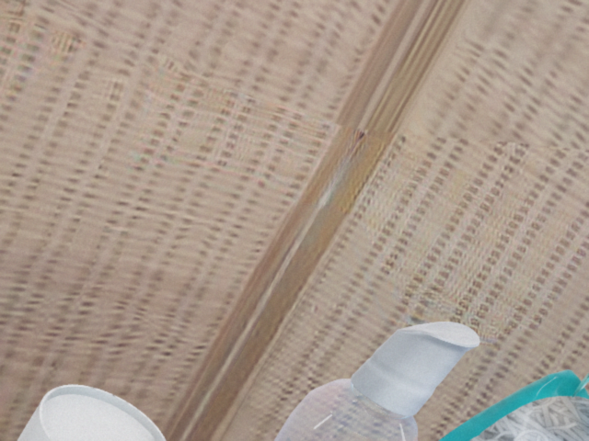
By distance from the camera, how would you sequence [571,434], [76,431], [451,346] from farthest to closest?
[571,434]
[451,346]
[76,431]

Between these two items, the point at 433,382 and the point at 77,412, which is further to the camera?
the point at 433,382

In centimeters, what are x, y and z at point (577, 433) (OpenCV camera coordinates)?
(16.4, 12.3, 69.6)

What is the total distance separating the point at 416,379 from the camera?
19.65 inches

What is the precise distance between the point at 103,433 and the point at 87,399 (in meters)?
0.020

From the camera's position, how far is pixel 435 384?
50.4 centimetres

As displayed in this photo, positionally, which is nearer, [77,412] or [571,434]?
[77,412]

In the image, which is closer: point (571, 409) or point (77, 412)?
point (77, 412)

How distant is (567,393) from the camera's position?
715 millimetres

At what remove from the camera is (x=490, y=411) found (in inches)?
28.60

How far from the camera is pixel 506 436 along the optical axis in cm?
69.7

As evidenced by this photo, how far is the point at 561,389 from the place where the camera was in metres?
0.714

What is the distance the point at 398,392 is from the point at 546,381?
24.2cm

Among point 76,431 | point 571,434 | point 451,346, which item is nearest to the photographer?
point 76,431

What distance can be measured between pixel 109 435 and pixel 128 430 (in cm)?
1.1

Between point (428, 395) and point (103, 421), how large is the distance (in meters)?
0.136

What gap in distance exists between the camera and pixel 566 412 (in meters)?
0.705

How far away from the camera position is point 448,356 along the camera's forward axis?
0.494m

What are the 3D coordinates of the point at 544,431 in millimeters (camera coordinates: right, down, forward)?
(144, 122, 693)

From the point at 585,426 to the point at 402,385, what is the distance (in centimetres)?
24.3

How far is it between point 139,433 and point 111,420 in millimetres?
12

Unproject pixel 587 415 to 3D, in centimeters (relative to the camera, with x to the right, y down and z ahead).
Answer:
(17.4, 11.6, 71.1)

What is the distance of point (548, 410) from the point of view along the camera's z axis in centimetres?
70.1
